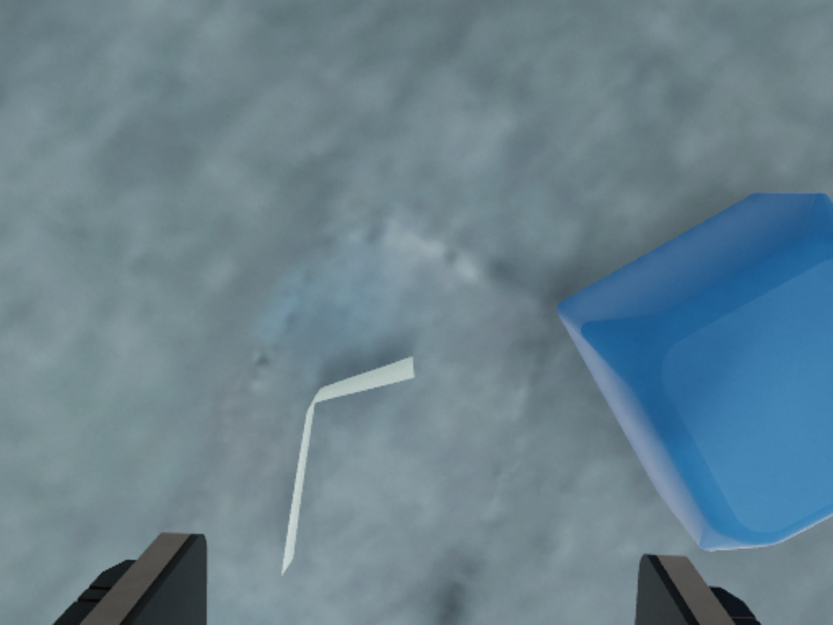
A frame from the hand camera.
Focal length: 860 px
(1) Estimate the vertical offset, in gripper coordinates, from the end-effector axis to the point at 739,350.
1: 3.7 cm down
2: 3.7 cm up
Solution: 2
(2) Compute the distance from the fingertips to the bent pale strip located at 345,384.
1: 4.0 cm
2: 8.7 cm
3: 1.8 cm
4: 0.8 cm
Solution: 2
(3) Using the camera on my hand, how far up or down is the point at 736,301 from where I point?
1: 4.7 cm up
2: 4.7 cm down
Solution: 1
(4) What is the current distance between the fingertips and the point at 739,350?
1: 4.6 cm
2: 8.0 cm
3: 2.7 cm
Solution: 2
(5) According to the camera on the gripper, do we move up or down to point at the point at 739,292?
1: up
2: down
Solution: 1
